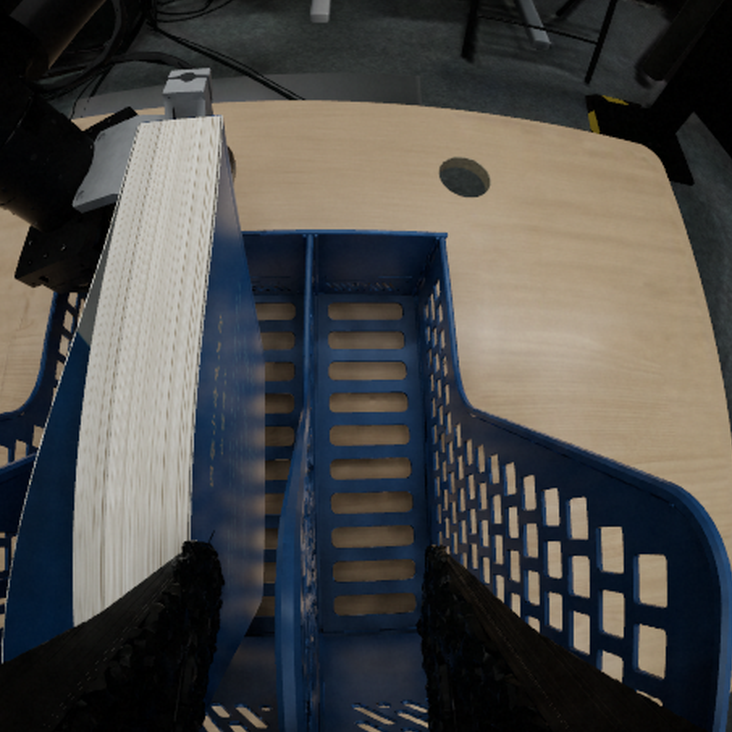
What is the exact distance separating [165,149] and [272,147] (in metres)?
0.328

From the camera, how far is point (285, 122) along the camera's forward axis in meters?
0.442

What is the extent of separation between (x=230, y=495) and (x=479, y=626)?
12.3 centimetres

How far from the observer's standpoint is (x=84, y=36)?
1117 mm

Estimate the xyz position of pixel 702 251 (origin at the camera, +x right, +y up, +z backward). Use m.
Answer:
(0.949, 0.337, -1.173)

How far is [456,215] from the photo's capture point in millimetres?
422

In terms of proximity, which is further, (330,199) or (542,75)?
(542,75)

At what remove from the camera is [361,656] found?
0.829 feet

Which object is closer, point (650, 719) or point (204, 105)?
point (650, 719)

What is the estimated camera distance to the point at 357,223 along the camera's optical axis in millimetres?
410

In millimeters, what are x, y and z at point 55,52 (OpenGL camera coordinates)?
(-151, 157, -180)

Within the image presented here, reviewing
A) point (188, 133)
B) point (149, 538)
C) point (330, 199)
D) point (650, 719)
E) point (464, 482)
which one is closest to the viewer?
point (650, 719)

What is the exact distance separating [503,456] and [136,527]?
5.81 inches

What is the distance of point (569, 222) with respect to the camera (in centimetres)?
43.3

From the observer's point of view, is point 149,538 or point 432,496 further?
point 432,496

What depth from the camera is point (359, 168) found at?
16.90 inches

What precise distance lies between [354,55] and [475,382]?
1.293 metres

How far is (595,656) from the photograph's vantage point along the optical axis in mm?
114

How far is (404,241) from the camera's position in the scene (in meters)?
0.310

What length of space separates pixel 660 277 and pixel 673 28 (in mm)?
848

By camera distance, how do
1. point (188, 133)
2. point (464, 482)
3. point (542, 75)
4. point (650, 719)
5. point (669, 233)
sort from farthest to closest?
point (542, 75), point (669, 233), point (464, 482), point (188, 133), point (650, 719)

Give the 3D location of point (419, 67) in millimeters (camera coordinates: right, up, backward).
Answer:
(156, 874, -1279)

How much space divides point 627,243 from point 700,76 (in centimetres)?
113.2
